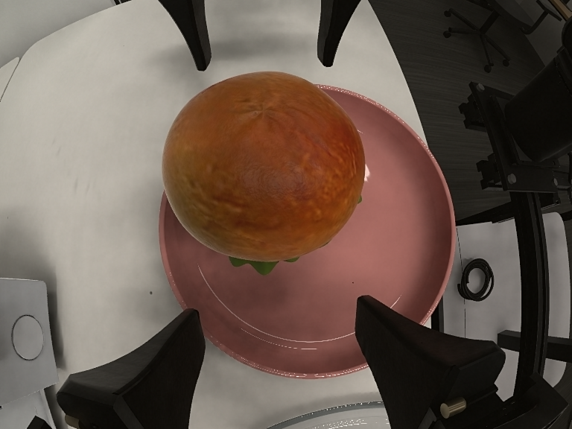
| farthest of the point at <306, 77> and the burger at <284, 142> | point at <306, 77> |
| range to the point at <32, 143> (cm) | 20 |
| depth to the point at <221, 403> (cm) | 16 |
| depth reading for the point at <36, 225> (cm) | 18 |
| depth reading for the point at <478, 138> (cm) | 110 |
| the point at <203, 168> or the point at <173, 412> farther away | point at <203, 168> |
